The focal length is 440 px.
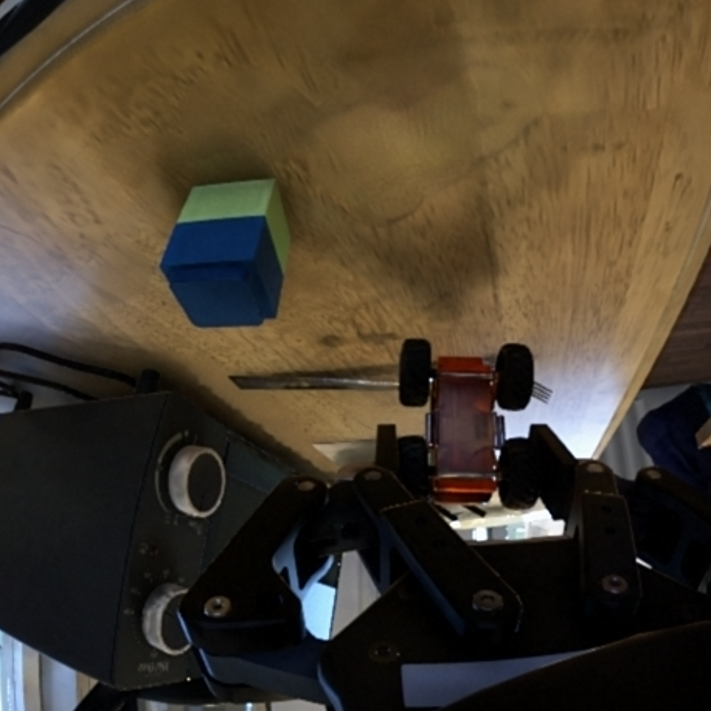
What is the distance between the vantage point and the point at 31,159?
0.421 feet

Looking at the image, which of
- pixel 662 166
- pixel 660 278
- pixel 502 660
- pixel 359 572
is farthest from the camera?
pixel 359 572

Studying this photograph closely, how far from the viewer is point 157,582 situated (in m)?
0.226

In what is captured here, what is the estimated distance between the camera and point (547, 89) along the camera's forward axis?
4.21 inches

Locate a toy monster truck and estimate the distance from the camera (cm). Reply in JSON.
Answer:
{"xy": [449, 432], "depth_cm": 17.3}

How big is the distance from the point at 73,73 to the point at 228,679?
16.8 centimetres

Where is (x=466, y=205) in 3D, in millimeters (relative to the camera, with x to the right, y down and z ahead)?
(40, -55, 153)

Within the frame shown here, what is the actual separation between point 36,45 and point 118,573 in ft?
0.815

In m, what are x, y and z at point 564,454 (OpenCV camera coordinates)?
(0.068, 0.032, 0.131)

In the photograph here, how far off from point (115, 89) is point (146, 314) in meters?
0.133

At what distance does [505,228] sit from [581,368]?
0.141 meters

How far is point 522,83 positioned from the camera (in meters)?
0.107

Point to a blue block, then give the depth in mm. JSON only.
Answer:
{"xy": [238, 266], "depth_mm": 130}

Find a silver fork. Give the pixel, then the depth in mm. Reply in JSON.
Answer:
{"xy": [292, 384], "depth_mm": 280}

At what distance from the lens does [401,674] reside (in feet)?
0.188

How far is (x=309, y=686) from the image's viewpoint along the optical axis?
0.209 ft

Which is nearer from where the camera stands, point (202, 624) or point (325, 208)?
point (202, 624)

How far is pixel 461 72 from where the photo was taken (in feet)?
0.350

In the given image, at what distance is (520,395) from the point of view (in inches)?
6.34

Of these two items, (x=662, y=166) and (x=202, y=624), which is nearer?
(x=202, y=624)
